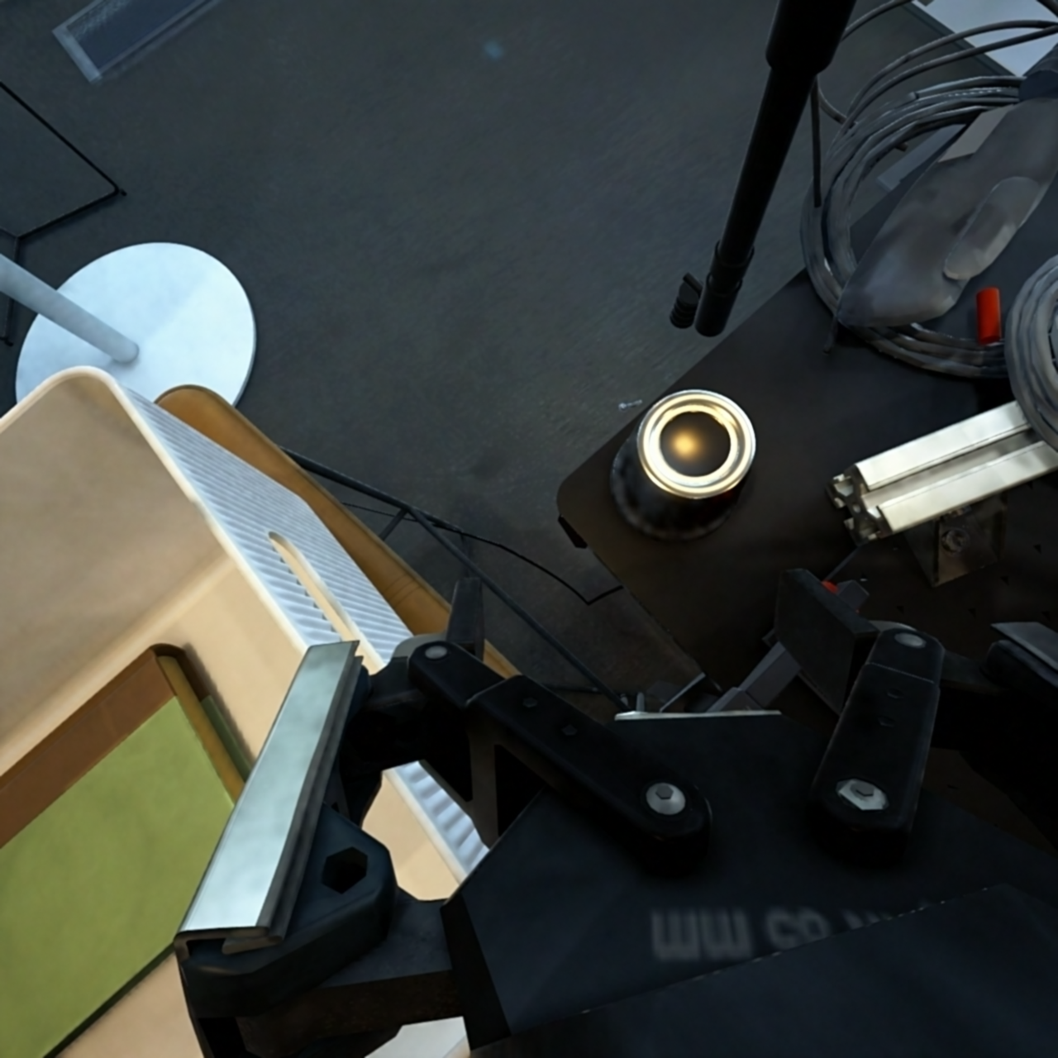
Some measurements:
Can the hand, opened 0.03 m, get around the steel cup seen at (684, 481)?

No

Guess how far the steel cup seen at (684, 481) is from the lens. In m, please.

0.266 m

